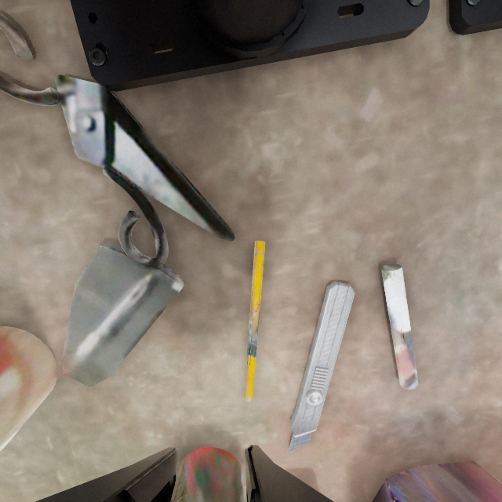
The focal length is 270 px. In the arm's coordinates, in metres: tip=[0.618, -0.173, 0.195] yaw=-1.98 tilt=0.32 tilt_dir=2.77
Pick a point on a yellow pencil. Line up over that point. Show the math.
Yellow pencil: pixel (255, 316)
Spot straight below the gripper: (229, 344)
Error right in the picture ≈ 0.021 m
Error up in the picture ≈ 0.029 m
Picture right, in the arm's axes = (cos(yaw), sin(yaw)) = (cos(-1.98), sin(-1.98)) = (-0.398, -0.917)
Picture up, in the arm's axes = (-sin(yaw), cos(yaw)) = (0.917, -0.398)
Move = error right · picture right + error up · picture up = 0.021 · (-0.398, -0.917) + 0.029 · (0.917, -0.398) = (0.018, -0.031) m
New position = tip + move = (0.618, -0.173) + (0.018, -0.031) = (0.636, -0.204) m
Distance to move = √(0.018² + (-0.031)²) = 0.036 m
Already lined up (within 0.02 m)? 0.036 ≥ 0.02, so no
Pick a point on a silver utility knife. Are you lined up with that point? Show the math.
Silver utility knife: pixel (318, 358)
Spot straight below the gripper: (229, 344)
Error right in the picture ≈ 0.073 m
Error up in the picture ≈ -0.008 m
Picture right, in the arm's axes = (cos(yaw), sin(yaw)) = (cos(-1.98), sin(-1.98)) = (-0.398, -0.917)
Picture up, in the arm's axes = (-sin(yaw), cos(yaw)) = (0.917, -0.398)
Move = error right · picture right + error up · picture up = 0.073 · (-0.398, -0.917) + (-0.008) · (0.917, -0.398) = (-0.036, -0.064) m
New position = tip + move = (0.618, -0.173) + (-0.036, -0.064) = (0.582, -0.237) m
Distance to move = √((-0.036)² + (-0.064)²) = 0.073 m
Lined up (within 0.02 m)? 0.073 ≥ 0.02, so no
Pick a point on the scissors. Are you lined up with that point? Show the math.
Scissors: pixel (133, 169)
Spot straight below the gripper: (229, 344)
Error right in the picture ≈ -0.061 m
Error up in the picture ≈ 0.139 m
Picture right, in the arm's axes = (cos(yaw), sin(yaw)) = (cos(-1.98), sin(-1.98)) = (-0.398, -0.917)
Picture up, in the arm's axes = (-sin(yaw), cos(yaw)) = (0.917, -0.398)
Move = error right · picture right + error up · picture up = -0.061 · (-0.398, -0.917) + 0.139 · (0.917, -0.398) = (0.152, 0.001) m
New position = tip + move = (0.618, -0.173) + (0.152, 0.001) = (0.770, -0.172) m
Distance to move = √(0.152² + 0.001²) = 0.152 m
Lined up (within 0.02 m)? 0.152 ≥ 0.02, so no
